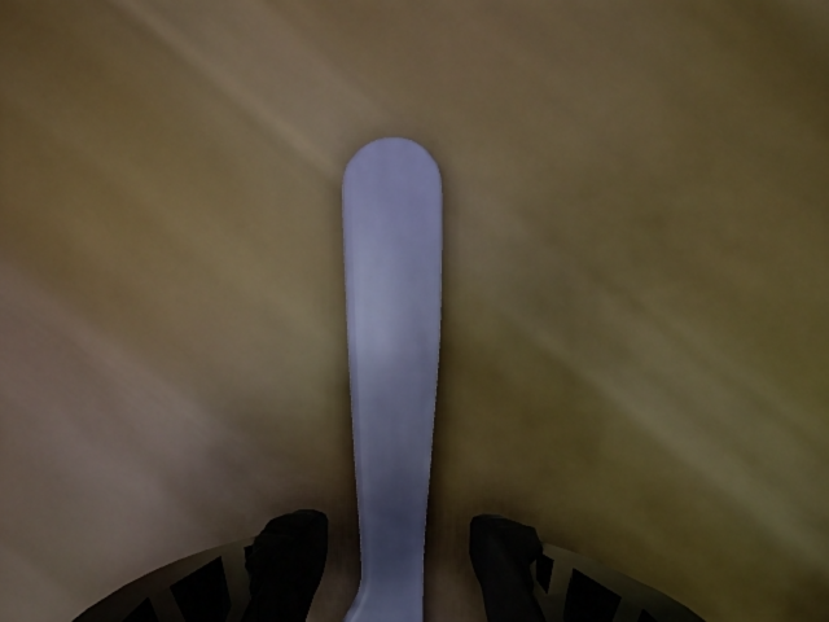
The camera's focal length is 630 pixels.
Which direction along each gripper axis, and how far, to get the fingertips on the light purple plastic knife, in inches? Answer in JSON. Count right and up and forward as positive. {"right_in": 0.1, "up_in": 1.3, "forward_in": 0.5}
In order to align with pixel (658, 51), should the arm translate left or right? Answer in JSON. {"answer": "right"}
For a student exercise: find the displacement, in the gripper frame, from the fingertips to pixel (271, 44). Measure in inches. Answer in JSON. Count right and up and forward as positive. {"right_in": -0.9, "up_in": 3.8, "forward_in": 1.1}
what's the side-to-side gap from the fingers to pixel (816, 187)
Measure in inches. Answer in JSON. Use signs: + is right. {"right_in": 3.5}
